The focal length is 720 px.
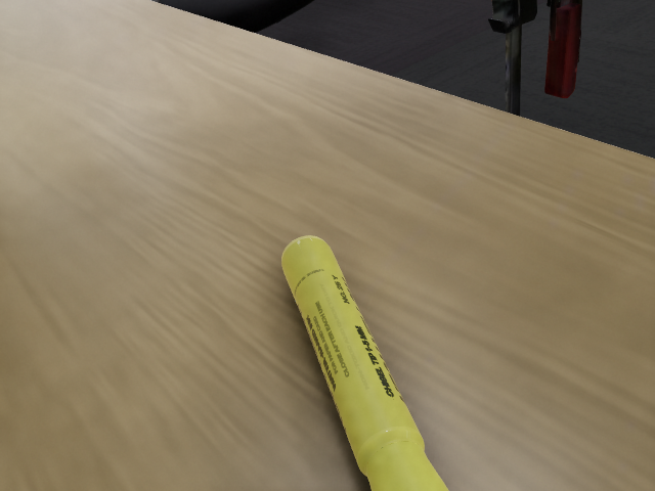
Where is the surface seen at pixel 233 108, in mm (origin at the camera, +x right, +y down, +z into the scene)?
(-50, -73, 385)

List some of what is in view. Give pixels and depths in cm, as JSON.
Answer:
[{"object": "yellow marker", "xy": [331, 308], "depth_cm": 21.0}]

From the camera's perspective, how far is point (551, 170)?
0.286m

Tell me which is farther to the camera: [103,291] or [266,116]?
[266,116]

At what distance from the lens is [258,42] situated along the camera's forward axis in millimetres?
467

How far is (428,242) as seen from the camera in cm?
25.9

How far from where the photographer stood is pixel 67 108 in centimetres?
42.2

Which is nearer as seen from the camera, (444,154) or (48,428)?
(48,428)

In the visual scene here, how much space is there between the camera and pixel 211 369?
22.2 centimetres

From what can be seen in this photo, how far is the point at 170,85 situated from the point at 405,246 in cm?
22.8

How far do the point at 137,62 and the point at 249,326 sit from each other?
293 millimetres

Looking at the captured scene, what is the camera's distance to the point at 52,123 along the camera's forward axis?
408 millimetres

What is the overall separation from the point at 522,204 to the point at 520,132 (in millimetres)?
58

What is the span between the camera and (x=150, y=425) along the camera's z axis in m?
0.207

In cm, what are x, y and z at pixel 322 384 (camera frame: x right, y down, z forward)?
(-0.1, 4.0, 21.0)

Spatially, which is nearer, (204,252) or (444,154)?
(204,252)

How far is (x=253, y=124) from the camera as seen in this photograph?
1.197 feet

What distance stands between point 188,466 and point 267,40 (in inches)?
13.19
